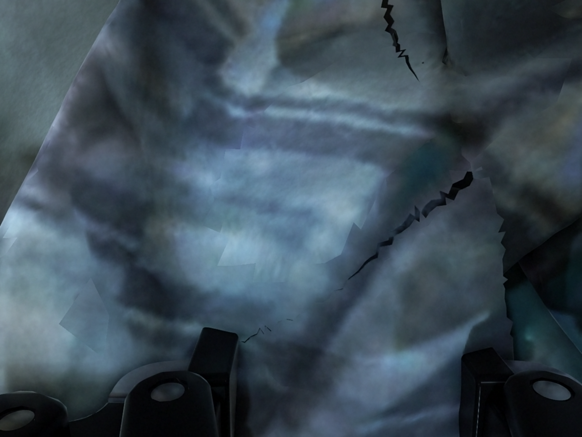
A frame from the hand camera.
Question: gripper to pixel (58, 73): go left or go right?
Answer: left

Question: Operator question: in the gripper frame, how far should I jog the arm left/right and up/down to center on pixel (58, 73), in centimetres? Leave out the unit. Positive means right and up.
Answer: [-9.3, 6.5]

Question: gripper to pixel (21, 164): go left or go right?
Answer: left

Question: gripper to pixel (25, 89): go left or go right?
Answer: left

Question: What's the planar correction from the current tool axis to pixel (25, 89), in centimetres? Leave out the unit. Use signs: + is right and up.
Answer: [-10.1, 5.9]

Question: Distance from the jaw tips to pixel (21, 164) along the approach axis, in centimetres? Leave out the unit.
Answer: 8.5

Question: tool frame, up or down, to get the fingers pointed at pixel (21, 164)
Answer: up

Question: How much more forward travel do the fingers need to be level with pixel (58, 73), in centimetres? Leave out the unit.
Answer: 7.2

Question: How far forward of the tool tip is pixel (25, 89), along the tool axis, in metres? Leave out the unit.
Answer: 0.065

